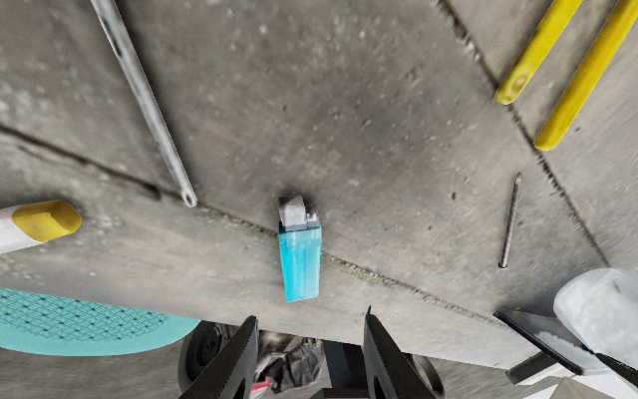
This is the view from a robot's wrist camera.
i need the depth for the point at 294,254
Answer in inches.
The camera is 5.1 inches from the point at 294,254.
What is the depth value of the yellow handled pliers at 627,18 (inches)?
Depth: 4.1 inches.
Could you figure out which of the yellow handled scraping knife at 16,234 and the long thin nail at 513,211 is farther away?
My answer is the long thin nail.
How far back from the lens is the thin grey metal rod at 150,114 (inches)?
It's roughly 3.4 inches from the lens.
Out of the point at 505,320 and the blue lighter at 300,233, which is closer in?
the blue lighter at 300,233
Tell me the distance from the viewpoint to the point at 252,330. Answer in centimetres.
That's 8.3 centimetres.
